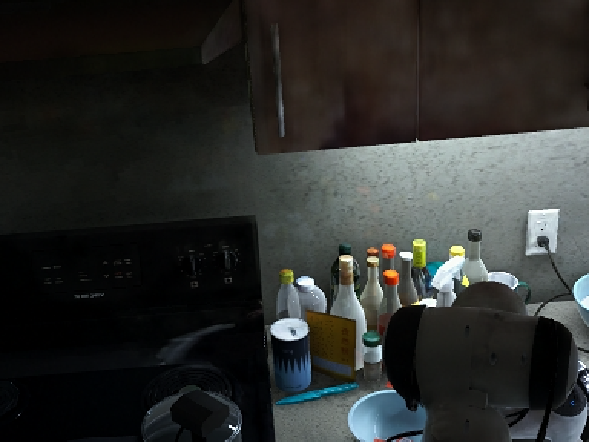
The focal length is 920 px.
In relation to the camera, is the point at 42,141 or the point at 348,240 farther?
the point at 348,240

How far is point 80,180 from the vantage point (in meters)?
2.025

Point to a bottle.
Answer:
[318, 303]

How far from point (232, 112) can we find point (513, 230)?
0.723 metres

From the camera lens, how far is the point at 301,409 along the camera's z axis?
1.957m

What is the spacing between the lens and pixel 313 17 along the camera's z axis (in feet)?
5.234

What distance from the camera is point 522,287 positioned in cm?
224.5

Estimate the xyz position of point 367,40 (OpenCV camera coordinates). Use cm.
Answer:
(12.9, -31.8, 162.2)

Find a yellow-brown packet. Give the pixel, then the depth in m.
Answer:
(329, 333), 1.992 m

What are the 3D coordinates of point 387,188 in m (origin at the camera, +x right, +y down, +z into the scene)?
(0.211, -0.075, 2.093)

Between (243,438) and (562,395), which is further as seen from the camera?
(243,438)

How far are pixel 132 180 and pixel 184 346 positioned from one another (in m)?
0.393

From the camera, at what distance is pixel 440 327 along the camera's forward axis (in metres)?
1.025

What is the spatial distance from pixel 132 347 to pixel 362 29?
2.997 feet

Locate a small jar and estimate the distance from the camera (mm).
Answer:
(370, 361), 1994 mm

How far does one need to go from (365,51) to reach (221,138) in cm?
48.8

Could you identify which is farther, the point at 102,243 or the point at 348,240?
the point at 348,240

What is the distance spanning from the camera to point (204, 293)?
202.4 centimetres

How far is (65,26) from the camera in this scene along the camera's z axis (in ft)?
4.923

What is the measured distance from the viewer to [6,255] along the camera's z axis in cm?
197.9
